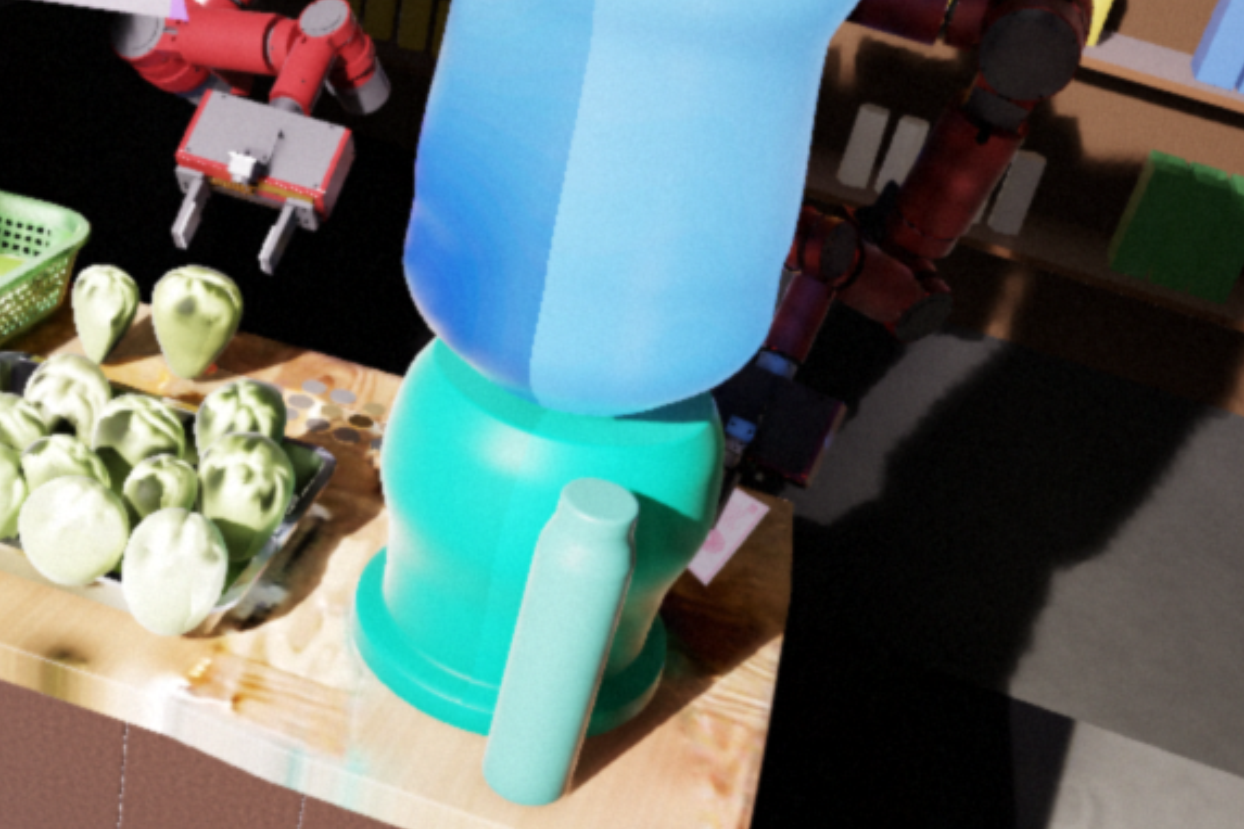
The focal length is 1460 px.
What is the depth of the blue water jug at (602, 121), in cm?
91.5
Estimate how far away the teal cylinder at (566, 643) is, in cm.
97.9
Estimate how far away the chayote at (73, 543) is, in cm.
107.5
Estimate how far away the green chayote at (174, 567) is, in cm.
105.4
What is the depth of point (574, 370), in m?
0.923
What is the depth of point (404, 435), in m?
1.039
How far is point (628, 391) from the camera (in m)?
0.941
